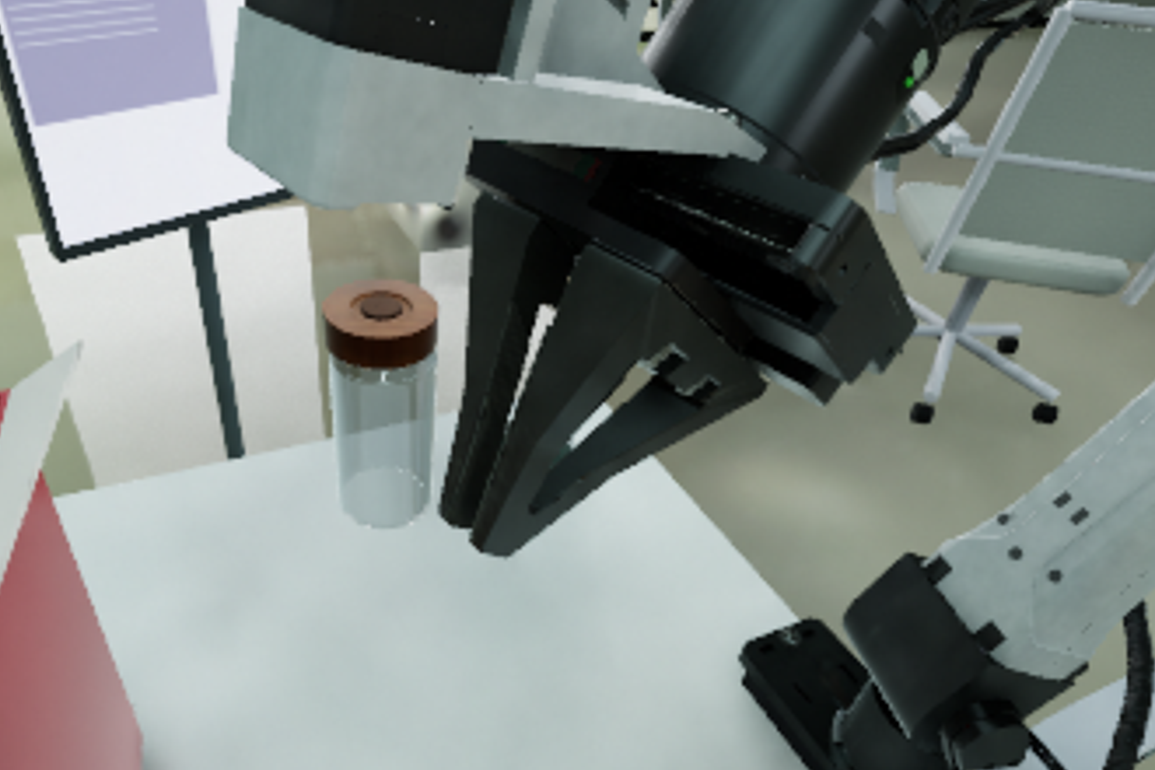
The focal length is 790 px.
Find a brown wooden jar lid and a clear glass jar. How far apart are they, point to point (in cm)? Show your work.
Brown wooden jar lid: pixel (355, 313), depth: about 53.4 cm
Clear glass jar: pixel (397, 449), depth: about 56.7 cm
Difference across the image: about 9.6 cm
Depth difference = 56.7 - 53.4 = 3.3 cm
Straight-line distance = sqrt(difference across the image^2 + depth difference^2) = sqrt(9.6^2 + 3.3^2) = 10.2 cm
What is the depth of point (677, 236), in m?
0.18
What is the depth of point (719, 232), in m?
0.15
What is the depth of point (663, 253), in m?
0.15
